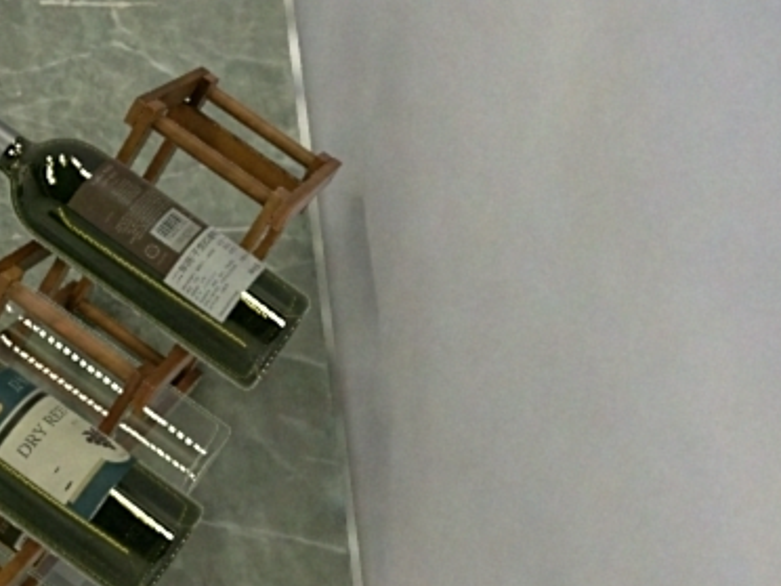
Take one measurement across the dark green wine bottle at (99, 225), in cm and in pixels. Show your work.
Real size: about 7.3 cm
Edge pixels: (71, 266), (136, 174)
Size in pixels = sqrt((136 - 71)^2 + (266 - 174)^2) = 113 px
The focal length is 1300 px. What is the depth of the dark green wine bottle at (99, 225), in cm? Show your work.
Distance from the camera = focal length * real size / size in pixels = 1300 * 7.3 / 113 = 84.0 cm
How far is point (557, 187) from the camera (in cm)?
61.5
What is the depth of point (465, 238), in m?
0.75
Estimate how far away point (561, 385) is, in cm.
61.8
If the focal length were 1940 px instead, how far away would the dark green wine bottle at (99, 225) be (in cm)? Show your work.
Distance from the camera = focal length * real size / size in pixels = 1940 * 7.3 / 113 = 125.3 cm
